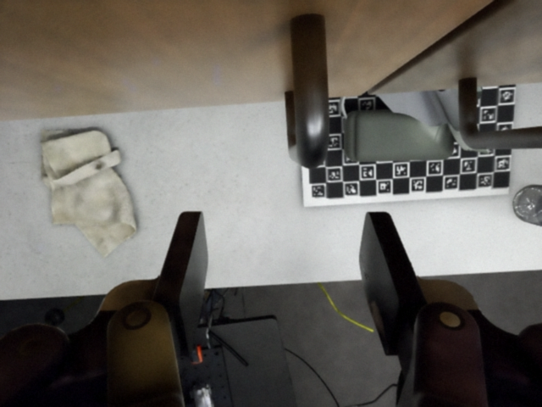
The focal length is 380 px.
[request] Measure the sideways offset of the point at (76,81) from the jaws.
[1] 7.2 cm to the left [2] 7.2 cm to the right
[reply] 1
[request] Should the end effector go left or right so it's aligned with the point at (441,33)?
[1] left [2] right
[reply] 2
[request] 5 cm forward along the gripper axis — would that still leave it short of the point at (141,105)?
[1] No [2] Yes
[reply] 2
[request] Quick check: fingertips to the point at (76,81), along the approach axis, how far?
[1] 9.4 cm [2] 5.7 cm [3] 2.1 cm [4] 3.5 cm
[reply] 4
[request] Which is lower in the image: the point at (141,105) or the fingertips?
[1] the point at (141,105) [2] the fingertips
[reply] 2
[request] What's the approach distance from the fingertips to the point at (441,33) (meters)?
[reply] 0.013 m.
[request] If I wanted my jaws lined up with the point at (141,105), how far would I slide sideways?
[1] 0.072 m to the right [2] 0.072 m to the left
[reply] 2
